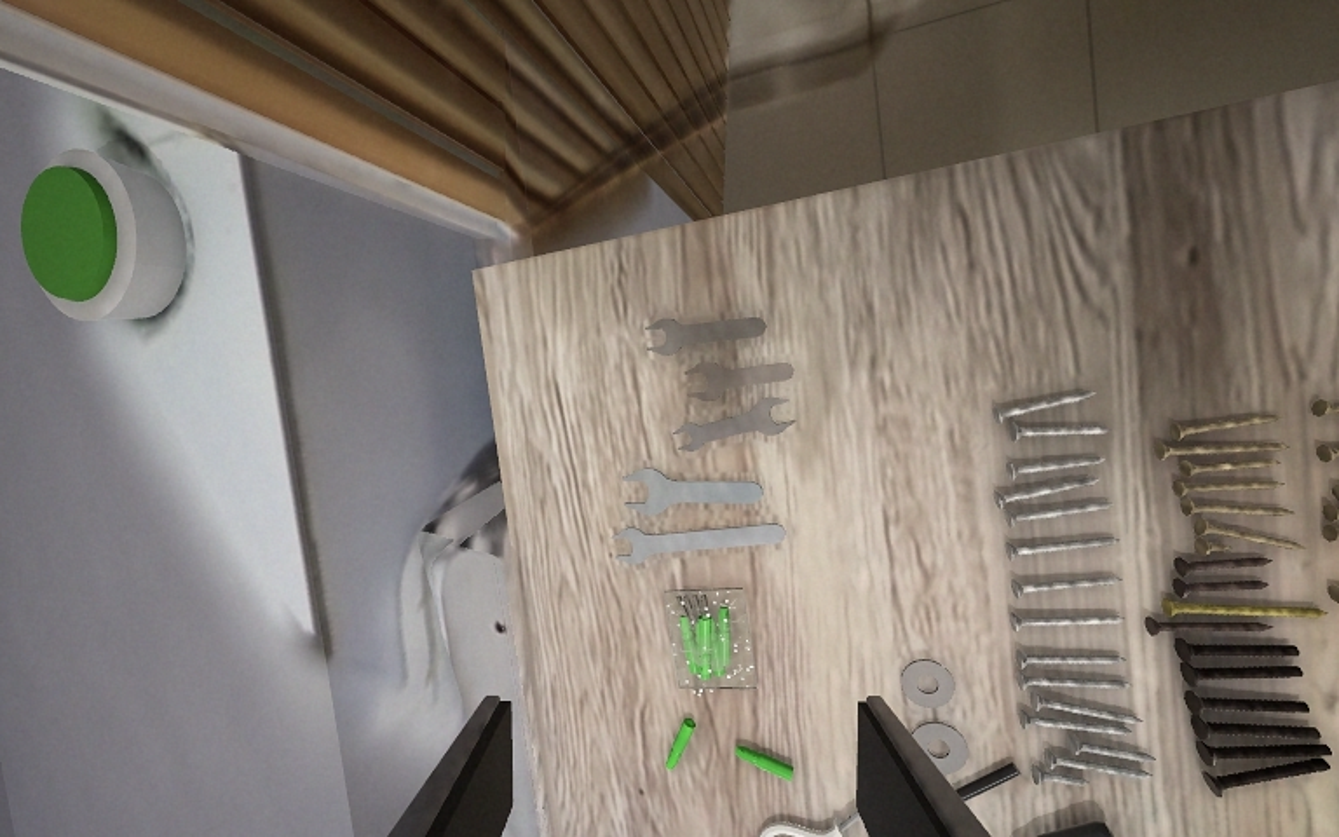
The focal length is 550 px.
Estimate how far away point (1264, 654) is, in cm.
20.5
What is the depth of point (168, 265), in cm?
24.1
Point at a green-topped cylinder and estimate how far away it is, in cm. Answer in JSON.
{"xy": [91, 265], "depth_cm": 22.7}
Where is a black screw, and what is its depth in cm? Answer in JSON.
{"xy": [1259, 752], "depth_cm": 20.8}
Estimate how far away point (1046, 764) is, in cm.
23.1
